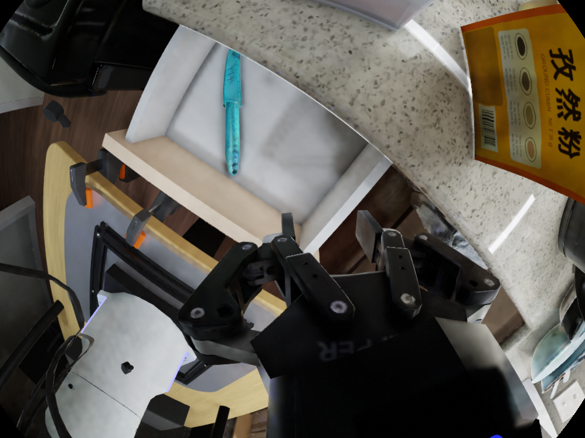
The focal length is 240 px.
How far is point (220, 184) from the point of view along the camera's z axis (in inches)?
11.42

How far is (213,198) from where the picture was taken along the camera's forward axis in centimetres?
25.6

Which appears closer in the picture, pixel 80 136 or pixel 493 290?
pixel 493 290

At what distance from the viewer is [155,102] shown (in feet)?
0.726

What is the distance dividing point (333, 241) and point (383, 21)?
3.660ft

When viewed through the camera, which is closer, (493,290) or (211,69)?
(493,290)

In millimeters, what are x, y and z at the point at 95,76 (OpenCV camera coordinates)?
(-195, -142, 147)

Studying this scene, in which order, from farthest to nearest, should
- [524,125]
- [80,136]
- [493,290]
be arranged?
[80,136], [524,125], [493,290]

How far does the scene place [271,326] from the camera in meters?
0.076

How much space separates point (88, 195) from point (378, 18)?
1.326 feet

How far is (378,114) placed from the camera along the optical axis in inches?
6.17

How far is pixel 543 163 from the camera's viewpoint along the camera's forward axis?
0.089 m

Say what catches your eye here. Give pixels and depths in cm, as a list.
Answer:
- teal knife [230,113]: 26.9 cm

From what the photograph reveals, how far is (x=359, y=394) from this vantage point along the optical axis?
0.113ft

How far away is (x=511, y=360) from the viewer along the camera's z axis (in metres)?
0.324

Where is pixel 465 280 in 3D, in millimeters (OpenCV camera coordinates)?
(76, 27, 82)

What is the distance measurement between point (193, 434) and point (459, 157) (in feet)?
6.688

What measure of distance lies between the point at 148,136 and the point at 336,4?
0.264 metres
